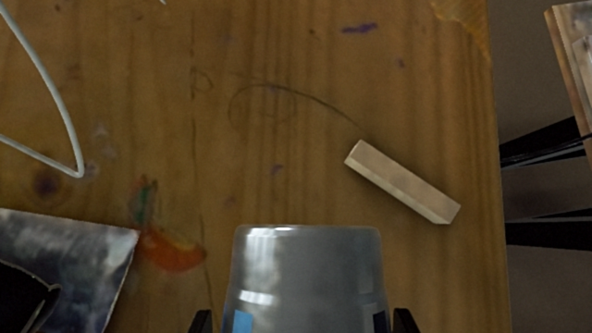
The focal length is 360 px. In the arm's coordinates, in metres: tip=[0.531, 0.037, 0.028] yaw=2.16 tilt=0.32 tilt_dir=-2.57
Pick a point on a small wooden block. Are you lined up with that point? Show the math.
Small wooden block: at (391, 175)
Where the gripper would land: (301, 309)
Gap right in the picture ≈ 0.057 m
Gap up in the picture ≈ 0.073 m
Picture right, in the arm's axes = (cos(yaw), sin(yaw)) = (cos(2.16), sin(2.16)) = (-0.556, 0.831)
Picture up, in the arm's axes = (-sin(yaw), cos(yaw)) = (-0.831, -0.556)
Move = gap right × picture right + gap up × picture up = 0.057 × (-0.556, 0.831) + 0.073 × (-0.831, -0.556) = (-0.092, 0.007) m
Goal = tip + move = (0.531, 0.037) + (-0.092, 0.007) = (0.439, 0.044) m
Length of the move = √((-0.092)² + 0.007²) = 0.092 m
Lined up (within 0.02 m)? 0.092 ≥ 0.02, so no
